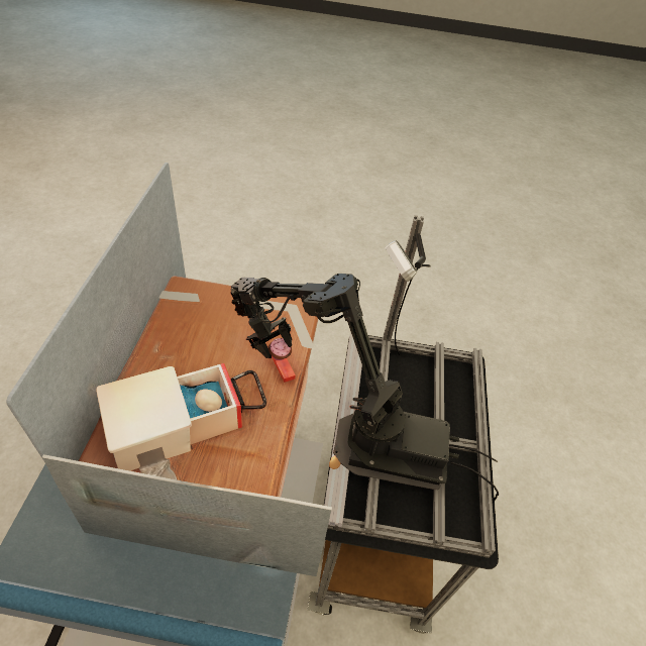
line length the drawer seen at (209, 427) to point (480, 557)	0.6 metres
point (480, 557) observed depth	1.0 metres
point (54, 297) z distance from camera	2.2 metres
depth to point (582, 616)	1.6 metres
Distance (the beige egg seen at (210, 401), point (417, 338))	1.3 metres
